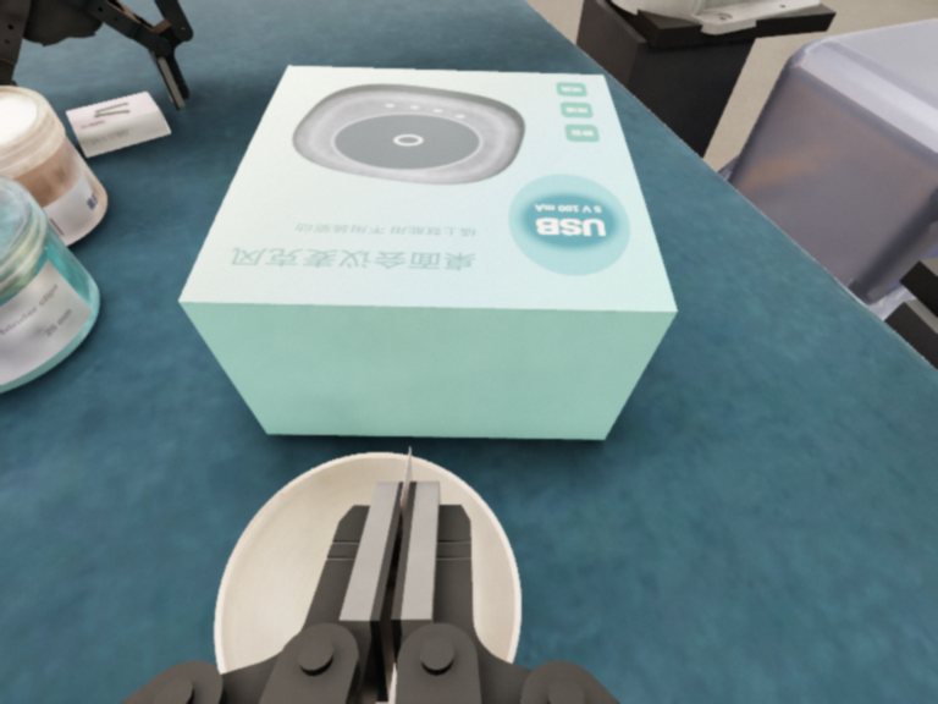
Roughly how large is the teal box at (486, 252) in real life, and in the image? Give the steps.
Actual size ≈ 16.1 cm
Endpoints: (201, 248), (660, 256)
Size in the image = √((660 − 201)² + (256 − 248)²) = 459 px
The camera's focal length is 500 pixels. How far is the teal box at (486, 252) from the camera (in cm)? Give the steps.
Distance from the camera = focal length × actual size ÷ size in the image = 500 × 16.1 ÷ 459 = 17.5 cm
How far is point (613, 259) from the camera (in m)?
0.178
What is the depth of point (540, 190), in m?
0.200
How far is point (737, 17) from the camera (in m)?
0.500
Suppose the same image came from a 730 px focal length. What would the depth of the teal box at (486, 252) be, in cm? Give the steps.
Distance from the camera = focal length × actual size ÷ size in the image = 730 × 16.1 ÷ 459 = 25.6 cm
